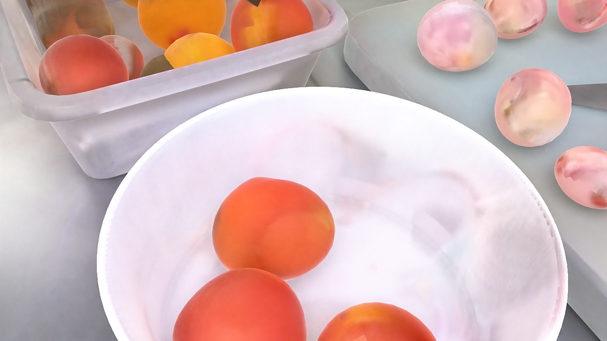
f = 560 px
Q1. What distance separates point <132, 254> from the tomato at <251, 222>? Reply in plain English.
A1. ~0.054 metres

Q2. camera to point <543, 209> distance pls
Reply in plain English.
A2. Looks like 0.239 metres.

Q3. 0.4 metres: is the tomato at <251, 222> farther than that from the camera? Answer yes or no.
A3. No

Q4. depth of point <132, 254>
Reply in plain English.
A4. Around 0.245 metres.

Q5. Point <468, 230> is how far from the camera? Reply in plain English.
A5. The camera is 0.289 metres from point <468, 230>.

